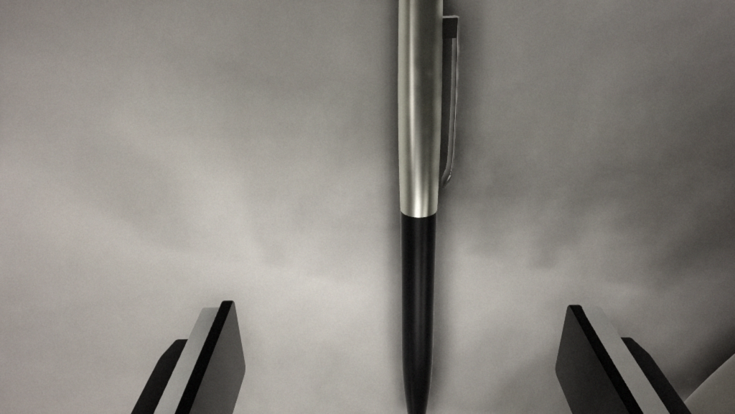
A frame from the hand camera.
pixel 124,189 distance from viewpoint: 12.8 centimetres
the pen at 416,282 z-depth: 12.9 centimetres
proximity winner pixel 244,413 vs pixel 420,53: Pixel 420,53
farther object (pixel 637,361 | pixel 316,198): Pixel 316,198
3D distance between the pen at 416,282 and pixel 420,53: 5.7 centimetres
